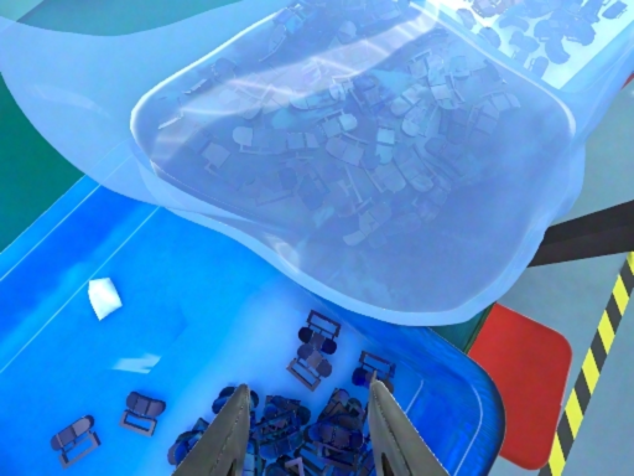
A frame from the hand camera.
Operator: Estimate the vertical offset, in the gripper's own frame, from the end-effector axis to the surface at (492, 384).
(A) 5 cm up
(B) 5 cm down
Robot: (B)
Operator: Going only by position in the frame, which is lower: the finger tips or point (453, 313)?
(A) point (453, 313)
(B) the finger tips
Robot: (B)
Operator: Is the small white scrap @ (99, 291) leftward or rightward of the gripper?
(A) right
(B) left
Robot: (B)
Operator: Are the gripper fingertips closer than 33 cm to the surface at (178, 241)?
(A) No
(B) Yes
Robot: (B)
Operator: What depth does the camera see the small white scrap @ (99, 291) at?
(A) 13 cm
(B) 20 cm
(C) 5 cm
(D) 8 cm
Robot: (B)
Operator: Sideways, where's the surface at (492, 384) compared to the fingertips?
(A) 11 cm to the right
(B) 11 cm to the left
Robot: (A)
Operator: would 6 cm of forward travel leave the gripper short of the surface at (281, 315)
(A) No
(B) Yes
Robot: (B)
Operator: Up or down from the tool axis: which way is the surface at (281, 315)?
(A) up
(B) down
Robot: (B)
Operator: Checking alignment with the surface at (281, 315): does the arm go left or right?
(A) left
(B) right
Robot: (A)
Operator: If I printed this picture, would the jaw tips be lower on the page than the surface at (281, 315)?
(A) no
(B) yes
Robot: (B)
